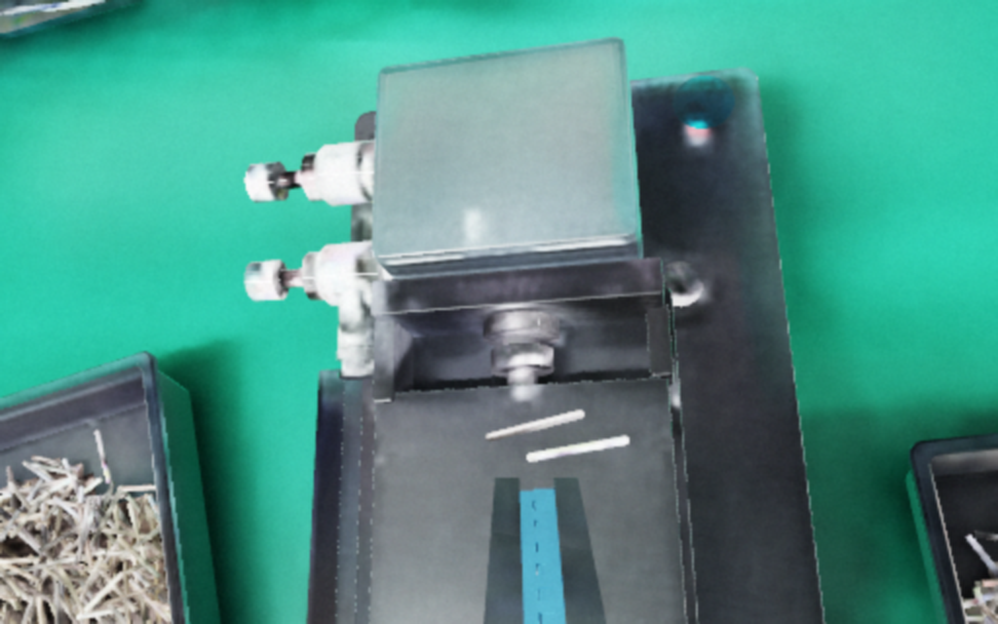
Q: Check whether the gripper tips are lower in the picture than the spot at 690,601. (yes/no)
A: No
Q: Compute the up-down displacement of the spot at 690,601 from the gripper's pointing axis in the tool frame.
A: Down 2.9 inches
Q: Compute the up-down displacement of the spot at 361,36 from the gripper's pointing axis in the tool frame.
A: Up 0.3 inches
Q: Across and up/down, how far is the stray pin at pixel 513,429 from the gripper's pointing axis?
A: Left 0.1 inches; down 1.4 inches
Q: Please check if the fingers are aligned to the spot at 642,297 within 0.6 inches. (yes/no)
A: No
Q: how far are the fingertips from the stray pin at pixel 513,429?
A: 3.2 inches
